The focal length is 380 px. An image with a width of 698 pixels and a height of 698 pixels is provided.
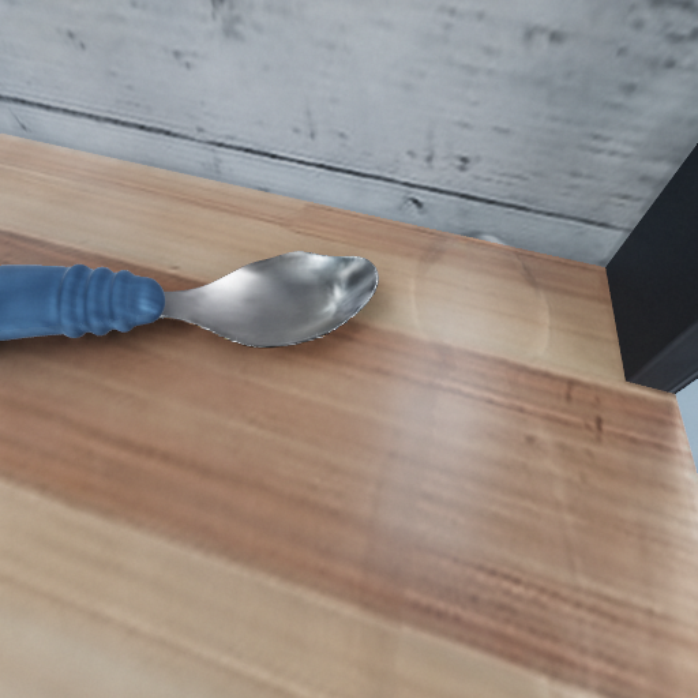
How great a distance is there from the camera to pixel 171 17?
10.2cm

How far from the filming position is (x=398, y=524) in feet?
0.228

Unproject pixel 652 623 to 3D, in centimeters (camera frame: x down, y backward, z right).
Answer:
(4.5, -6.2, 4.9)

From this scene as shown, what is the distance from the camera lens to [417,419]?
0.272 feet

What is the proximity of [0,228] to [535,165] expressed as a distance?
0.156m

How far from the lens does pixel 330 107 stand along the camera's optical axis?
10.7 centimetres

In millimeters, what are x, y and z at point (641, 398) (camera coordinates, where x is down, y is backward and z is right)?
(12, -89, 68)

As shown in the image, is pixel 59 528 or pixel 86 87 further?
pixel 86 87

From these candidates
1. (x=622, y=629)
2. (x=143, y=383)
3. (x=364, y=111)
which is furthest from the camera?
(x=364, y=111)

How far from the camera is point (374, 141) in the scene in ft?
0.364

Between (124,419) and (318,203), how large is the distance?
0.298 feet

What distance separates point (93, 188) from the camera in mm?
130

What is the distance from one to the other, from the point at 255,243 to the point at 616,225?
0.345ft

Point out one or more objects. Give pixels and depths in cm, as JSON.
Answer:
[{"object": "spoon", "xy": [325, 292], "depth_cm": 10.1}]

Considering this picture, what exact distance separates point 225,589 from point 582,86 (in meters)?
0.127

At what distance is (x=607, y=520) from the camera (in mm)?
72

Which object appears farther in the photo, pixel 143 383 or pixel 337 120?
pixel 337 120

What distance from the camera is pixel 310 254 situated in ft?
0.345
